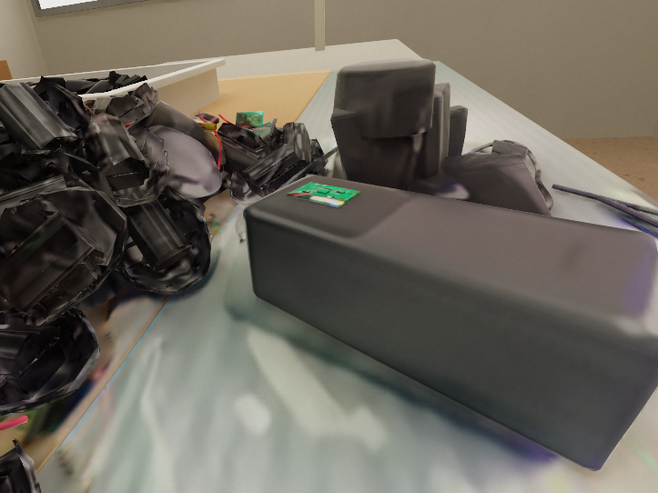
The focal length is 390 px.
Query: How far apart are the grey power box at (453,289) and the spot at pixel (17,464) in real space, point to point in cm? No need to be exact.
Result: Somewhere around 13 cm.
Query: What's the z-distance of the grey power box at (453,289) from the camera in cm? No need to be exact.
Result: I'd say 12 cm.
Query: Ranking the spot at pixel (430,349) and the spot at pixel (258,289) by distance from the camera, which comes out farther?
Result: Farther: the spot at pixel (258,289)
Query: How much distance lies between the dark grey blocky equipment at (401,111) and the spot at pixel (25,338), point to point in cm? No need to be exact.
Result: I'd say 18 cm.
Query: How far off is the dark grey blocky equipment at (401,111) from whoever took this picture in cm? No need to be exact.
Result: Somewhere near 19 cm.
